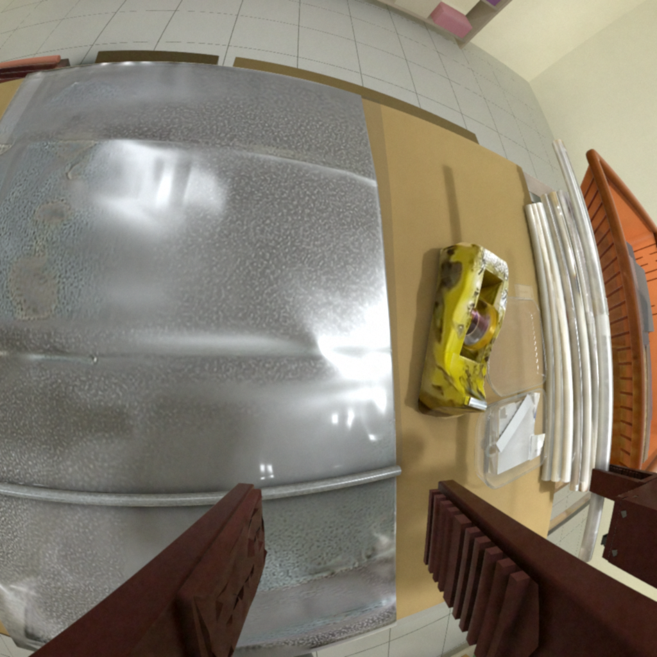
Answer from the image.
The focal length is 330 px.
Quick one: depth of the long whitish tube at (601, 338)? The distance from the camera to the long whitish tube at (601, 338) is 22.4 cm.
depth from camera for the yellow tape dispenser at (461, 308) From where the picture was taken, the yellow tape dispenser at (461, 308) is about 28.7 cm away.
Check which of the thin grey rod at (82, 500) and the point at (494, 464) is farther from the camera. Between the thin grey rod at (82, 500) and the point at (494, 464), the greater distance from the camera belongs to the point at (494, 464).
Please estimate how far the thin grey rod at (82, 500) lies from the yellow tape dispenser at (461, 308). A straight line from the thin grey rod at (82, 500) to the yellow tape dispenser at (461, 308) would be 36.2 cm long.
What distance is the point at (307, 74) from the camera at? Measured from the camera, the point at (307, 74) is 105.3 cm away.
Measure how much further back the point at (625, 386) is relative to the point at (108, 499). The point at (625, 386) is more remote from the camera than the point at (108, 499) by 14.8 cm.
Find the depth of the point at (138, 532). The range from the camera to the point at (138, 532) is 19.6 cm.
What's the depth to the point at (316, 518)? Looking through the camera, the point at (316, 518) is about 25.3 cm away.
